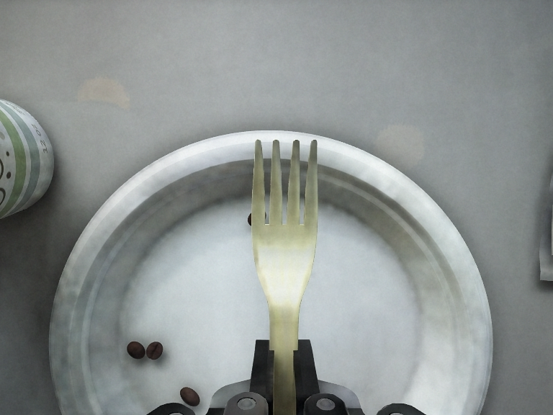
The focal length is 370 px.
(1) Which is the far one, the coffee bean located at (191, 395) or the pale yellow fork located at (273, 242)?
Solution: It's the coffee bean.
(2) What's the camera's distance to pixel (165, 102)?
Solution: 18.8 centimeters, roughly.
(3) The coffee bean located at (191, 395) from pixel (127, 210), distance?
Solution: I get 10.8 centimeters.
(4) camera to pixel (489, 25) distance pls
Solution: 18.3 centimeters.
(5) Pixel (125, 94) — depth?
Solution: Maybe 18.7 centimeters.
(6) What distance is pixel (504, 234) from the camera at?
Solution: It's 19.8 centimeters away.
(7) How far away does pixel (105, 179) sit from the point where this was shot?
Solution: About 19.3 centimeters from the camera.
